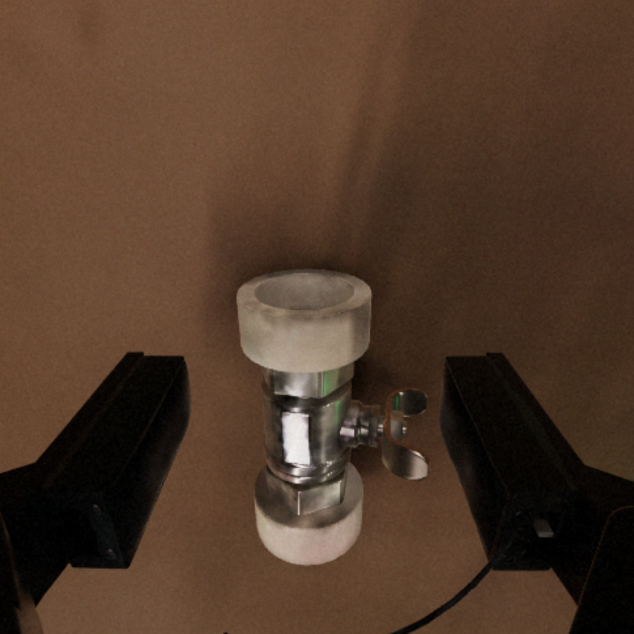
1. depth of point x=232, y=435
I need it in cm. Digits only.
20
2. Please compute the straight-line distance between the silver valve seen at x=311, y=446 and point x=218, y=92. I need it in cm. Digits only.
12
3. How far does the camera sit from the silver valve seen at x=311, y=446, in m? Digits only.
0.15
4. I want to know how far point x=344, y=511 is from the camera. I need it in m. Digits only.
0.17
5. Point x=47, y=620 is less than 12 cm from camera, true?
No
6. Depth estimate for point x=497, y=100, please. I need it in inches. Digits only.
6
